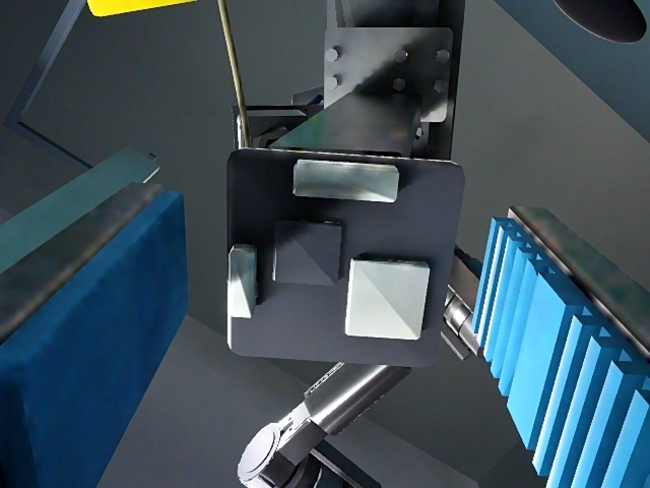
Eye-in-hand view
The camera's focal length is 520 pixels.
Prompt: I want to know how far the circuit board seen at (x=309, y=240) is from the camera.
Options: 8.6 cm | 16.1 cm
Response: 8.6 cm

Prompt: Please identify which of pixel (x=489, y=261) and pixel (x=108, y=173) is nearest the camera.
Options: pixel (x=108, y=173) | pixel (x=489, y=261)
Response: pixel (x=489, y=261)

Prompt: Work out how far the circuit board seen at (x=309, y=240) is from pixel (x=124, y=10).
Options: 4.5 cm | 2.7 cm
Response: 4.5 cm

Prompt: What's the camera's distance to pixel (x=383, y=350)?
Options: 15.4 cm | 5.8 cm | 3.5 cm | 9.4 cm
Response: 9.4 cm

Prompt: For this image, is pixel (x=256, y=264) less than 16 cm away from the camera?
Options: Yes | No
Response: Yes

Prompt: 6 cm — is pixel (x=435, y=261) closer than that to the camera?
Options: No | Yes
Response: No

